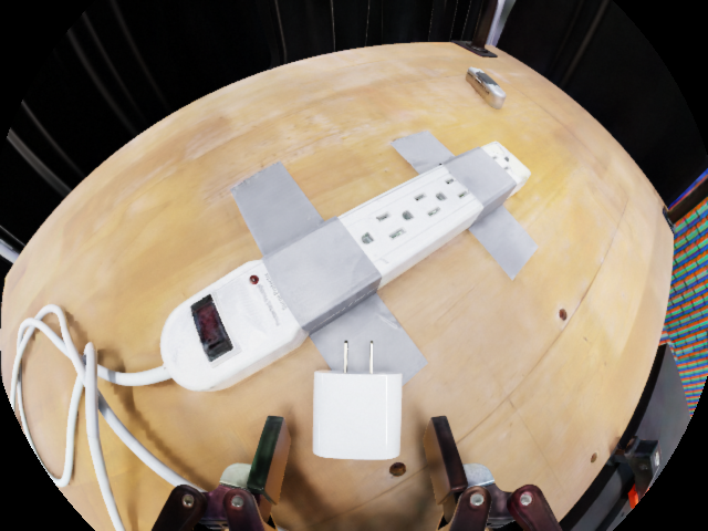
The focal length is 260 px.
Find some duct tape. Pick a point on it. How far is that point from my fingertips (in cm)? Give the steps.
Where the fingertips would meet: pixel (356, 420), depth ≈ 10.4 cm
Duct tape: pixel (310, 287), depth ≈ 12.3 cm
Forward = object depth − fingertip depth = 12.3 − 10.4 = 1.9 cm
Right of the fingertips ≈ -2.2 cm
Down from the fingertips ≈ -6.2 cm
Straight-line distance = √(forward² + right² + down²) = √(1.9² + (-2.2)² + (-6.2)²) = 6.8 cm
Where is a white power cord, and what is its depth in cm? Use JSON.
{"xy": [87, 368], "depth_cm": 8.5}
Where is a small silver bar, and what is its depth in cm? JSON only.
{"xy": [478, 81], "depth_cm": 25.2}
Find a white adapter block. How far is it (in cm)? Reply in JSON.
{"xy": [343, 427], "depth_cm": 9.8}
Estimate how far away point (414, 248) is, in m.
0.134
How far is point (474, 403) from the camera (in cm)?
12.5
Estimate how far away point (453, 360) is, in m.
0.136
